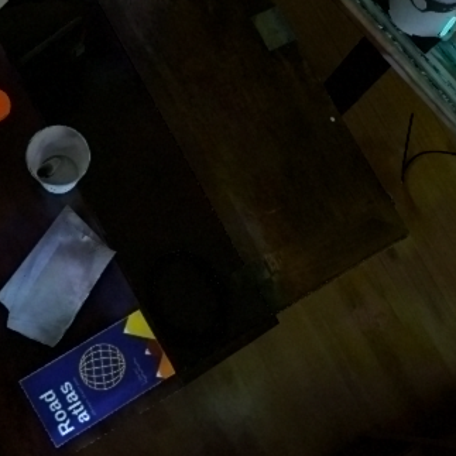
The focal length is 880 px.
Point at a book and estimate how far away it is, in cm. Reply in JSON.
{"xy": [76, 374], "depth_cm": 124.1}
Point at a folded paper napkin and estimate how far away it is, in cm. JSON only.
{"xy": [71, 266], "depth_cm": 130.5}
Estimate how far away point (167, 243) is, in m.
1.611
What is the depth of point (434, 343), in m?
2.534
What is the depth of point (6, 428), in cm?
122.8
